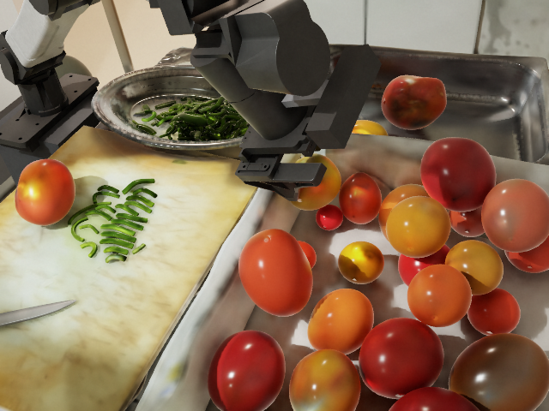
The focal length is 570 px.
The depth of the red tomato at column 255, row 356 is 19.6 inches.
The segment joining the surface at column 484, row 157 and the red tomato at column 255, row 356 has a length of 11.8 inches.
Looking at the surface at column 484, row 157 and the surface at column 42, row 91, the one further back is the surface at column 42, row 91.
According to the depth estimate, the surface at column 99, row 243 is 27.8 inches from the camera.
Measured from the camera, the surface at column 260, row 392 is 19.2 inches away.
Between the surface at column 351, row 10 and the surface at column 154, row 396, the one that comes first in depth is the surface at column 154, row 396.
